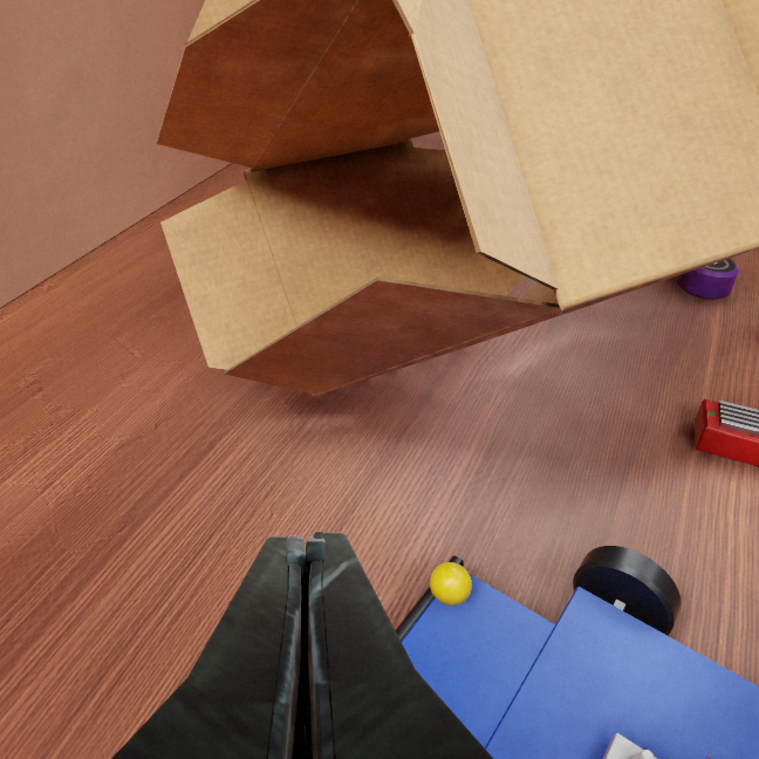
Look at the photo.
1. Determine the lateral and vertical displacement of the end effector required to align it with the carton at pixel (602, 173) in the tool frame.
10.0 cm right / 1.1 cm up
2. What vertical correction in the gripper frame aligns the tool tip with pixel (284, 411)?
20.2 cm down
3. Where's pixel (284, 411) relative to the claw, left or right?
left
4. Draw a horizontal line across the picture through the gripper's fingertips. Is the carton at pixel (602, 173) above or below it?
above
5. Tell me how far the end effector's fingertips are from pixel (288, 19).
26.9 cm
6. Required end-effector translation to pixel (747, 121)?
16.6 cm right / 2.2 cm up / 21.3 cm forward
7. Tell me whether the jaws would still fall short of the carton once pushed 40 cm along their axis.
no
